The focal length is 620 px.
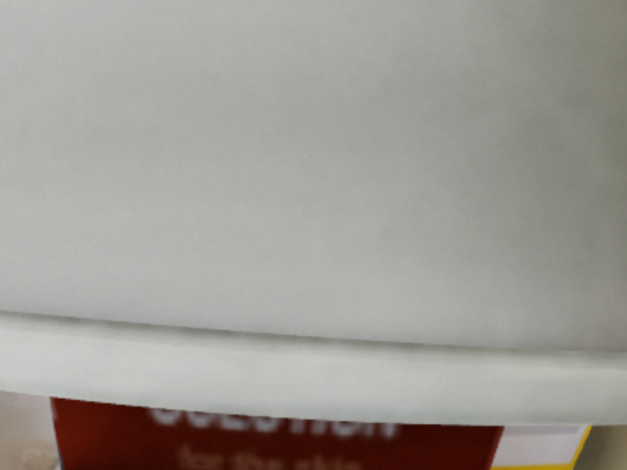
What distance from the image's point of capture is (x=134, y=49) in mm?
43

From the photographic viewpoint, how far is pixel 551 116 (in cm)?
4.5

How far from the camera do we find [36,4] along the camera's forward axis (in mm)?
43

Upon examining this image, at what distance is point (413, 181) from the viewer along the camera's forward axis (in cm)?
4.4

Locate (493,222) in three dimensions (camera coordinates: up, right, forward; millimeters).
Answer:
(1, 13, 45)

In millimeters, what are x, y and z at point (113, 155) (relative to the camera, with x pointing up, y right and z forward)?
(6, -14, 43)

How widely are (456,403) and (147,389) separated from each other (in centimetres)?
2.1

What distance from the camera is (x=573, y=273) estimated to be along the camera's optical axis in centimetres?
4.5

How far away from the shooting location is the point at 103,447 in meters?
0.067

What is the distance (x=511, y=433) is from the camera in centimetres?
14.3

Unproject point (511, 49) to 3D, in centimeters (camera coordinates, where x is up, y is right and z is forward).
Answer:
(1.5, 1.6, 4.5)

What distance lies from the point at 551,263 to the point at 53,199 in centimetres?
3.7

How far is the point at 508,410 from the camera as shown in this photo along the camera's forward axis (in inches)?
1.65

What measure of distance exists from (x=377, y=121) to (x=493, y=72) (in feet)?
0.034

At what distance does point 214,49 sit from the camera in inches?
1.71

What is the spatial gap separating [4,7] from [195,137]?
20 millimetres
